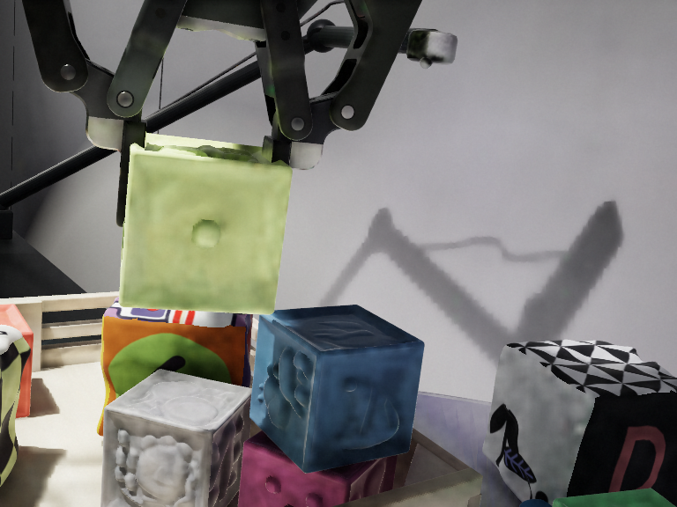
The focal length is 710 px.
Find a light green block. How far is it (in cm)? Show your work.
Location: (219, 246)
Endpoints: (125, 219), (284, 234)
Size in the image = √((284 − 125)² + (234 − 219)²) = 160 px
Actual size ≈ 5.3 cm
Depth = focal length × actual size / size in the image = 710 × 5.3 / 160 = 23.5 cm
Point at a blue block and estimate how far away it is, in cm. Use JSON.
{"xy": [333, 383], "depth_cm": 28.9}
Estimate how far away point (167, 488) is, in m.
0.326
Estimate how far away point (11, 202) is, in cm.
108.7
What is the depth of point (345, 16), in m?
1.293
